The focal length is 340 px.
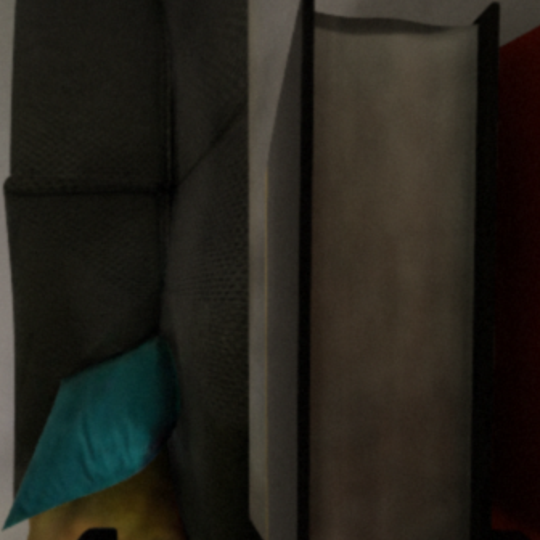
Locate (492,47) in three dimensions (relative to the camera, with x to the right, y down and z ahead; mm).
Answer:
(49, -49, 77)

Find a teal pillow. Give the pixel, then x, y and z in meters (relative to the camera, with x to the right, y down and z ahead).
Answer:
(90, 412), at (-0.321, 0.255, 0.609)

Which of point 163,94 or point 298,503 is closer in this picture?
point 298,503

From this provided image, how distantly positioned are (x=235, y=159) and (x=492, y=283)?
0.52 m

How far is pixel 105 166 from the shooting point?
86.3cm

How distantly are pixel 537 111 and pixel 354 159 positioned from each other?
0.175ft

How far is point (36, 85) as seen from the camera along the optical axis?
2.713ft

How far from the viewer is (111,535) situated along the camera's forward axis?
2.96 inches

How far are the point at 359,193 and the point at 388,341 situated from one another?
35 mm

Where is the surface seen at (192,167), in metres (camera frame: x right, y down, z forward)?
(-0.189, -0.250, 0.840)

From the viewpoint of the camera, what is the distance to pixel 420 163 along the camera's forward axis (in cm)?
8.1

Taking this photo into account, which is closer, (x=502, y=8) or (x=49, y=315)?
(x=502, y=8)

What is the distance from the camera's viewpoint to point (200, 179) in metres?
0.74

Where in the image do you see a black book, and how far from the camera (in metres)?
(372,413), 0.080 metres

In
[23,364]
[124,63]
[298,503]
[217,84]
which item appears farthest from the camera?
[124,63]

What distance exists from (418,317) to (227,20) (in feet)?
2.26

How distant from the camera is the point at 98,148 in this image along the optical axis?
85.8 centimetres

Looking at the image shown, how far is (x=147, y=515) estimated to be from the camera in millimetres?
678

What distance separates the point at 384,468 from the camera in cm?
8.0
